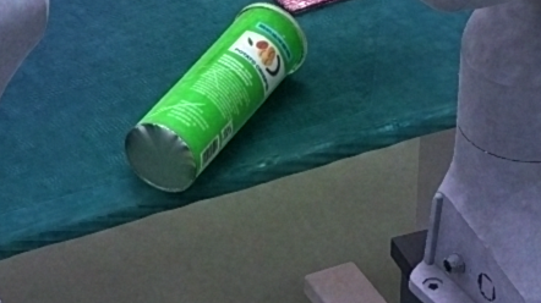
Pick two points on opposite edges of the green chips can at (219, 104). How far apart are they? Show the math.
Real span ≈ 6.5 cm
Edge pixels: (186, 73), (242, 126)
Span in pixels = √((242 − 186)² + (126 − 73)²) = 77 px
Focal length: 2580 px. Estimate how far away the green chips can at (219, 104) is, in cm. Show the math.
Distance = focal length × real span ÷ span in pixels = 2580 × 6.5 ÷ 77 = 217.8 cm
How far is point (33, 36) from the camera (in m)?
1.758
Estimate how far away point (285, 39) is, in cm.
225.6
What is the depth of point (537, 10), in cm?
191.9
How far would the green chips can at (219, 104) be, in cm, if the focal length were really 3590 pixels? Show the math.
Distance = focal length × real span ÷ span in pixels = 3590 × 6.5 ÷ 77 = 303.1 cm
